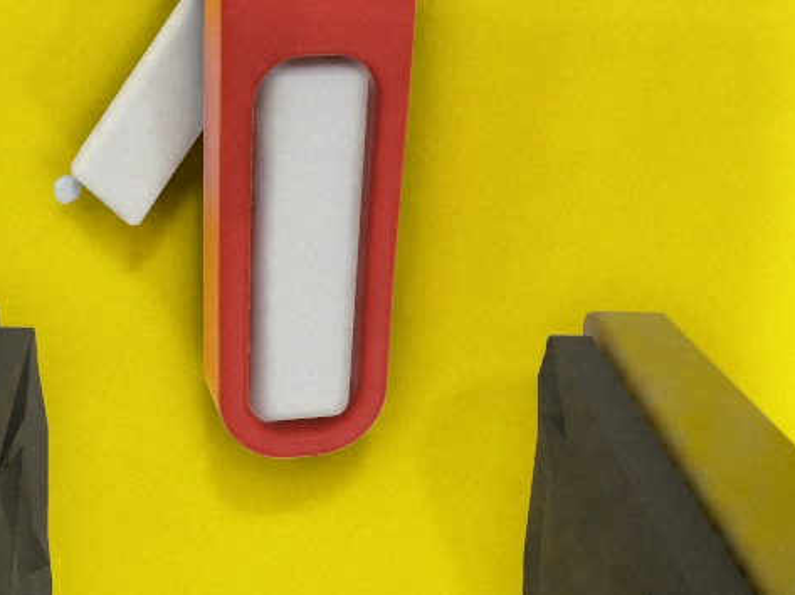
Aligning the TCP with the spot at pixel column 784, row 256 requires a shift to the right.
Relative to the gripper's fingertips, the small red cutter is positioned 1 mm to the left, 17 mm up and 24 mm forward.
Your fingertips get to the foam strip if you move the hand 8 mm to the left, 18 mm up and 30 mm forward.
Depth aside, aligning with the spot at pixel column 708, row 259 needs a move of 30 mm to the right and 5 mm up.
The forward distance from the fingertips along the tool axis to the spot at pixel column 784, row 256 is 35 mm.
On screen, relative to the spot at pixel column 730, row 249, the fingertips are lower.
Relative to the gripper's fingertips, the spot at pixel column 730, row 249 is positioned 32 mm to the right, 6 mm up and 35 mm forward.
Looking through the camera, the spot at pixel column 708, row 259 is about 110 mm away.
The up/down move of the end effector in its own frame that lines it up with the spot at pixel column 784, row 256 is 6 mm up.
